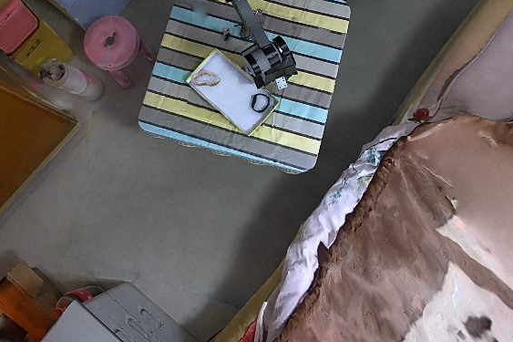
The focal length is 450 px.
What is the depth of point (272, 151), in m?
1.48
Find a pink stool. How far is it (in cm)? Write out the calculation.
Pixel: (111, 28)
Edges: (100, 67), (135, 29)
Size in pixels = √((135 - 100)² + (67 - 29)²) = 52 px
Actual size ≈ 21.5 cm
Distance = focal length × actual size / size in pixels = 450 × 21.5 / 52 = 186.1 cm
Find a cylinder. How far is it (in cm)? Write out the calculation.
Pixel: (51, 73)
Edges: (41, 66), (85, 88)
Size in pixels = √((85 - 41)² + (88 - 66)²) = 49 px
Actual size ≈ 19.7 cm
Distance = focal length × actual size / size in pixels = 450 × 19.7 / 49 = 180.9 cm
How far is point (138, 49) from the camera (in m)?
1.93
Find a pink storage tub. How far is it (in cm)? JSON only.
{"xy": [21, 18], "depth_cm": 167.7}
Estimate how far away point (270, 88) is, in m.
1.52
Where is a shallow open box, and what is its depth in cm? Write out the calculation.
Pixel: (231, 93)
Edges: (200, 64), (265, 119)
Size in pixels = √((265 - 200)² + (119 - 64)²) = 85 px
Actual size ≈ 28.9 cm
Distance = focal length × actual size / size in pixels = 450 × 28.9 / 85 = 153.0 cm
